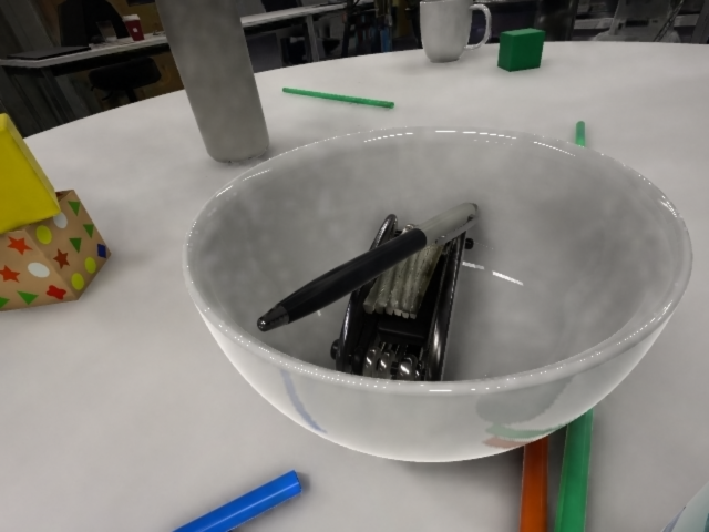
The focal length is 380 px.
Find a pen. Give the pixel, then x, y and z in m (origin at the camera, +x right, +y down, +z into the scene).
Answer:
(384, 261), at (0.010, -0.002, 0.125)

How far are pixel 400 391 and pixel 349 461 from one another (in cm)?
8.9

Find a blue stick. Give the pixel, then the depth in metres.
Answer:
[263,498], 0.130 metres

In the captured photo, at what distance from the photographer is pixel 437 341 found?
0.14 metres

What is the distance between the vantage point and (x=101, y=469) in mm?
153

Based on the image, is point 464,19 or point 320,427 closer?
point 320,427

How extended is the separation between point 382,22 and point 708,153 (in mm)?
1229

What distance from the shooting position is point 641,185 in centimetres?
12.3

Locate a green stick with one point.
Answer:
(370, 101)

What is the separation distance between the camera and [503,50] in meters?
0.61

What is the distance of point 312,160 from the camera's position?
0.603 ft

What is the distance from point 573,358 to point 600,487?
0.09m

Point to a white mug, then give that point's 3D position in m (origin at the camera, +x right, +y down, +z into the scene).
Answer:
[447, 45], at (0.166, -0.393, 0.686)

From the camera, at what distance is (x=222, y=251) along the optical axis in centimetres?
14.1

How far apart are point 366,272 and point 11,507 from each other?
163 millimetres

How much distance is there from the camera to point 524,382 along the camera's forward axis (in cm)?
7.0

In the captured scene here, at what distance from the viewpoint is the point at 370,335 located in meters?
0.16

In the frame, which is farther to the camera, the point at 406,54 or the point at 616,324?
the point at 406,54

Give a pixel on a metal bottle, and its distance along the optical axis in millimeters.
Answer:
[196, 50], 342 millimeters

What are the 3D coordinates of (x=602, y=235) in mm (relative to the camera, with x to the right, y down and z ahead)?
(90, -11, 139)

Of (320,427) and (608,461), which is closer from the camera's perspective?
(320,427)

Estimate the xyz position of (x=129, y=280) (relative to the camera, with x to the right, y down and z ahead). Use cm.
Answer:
(-15.1, 1.0, 25.7)
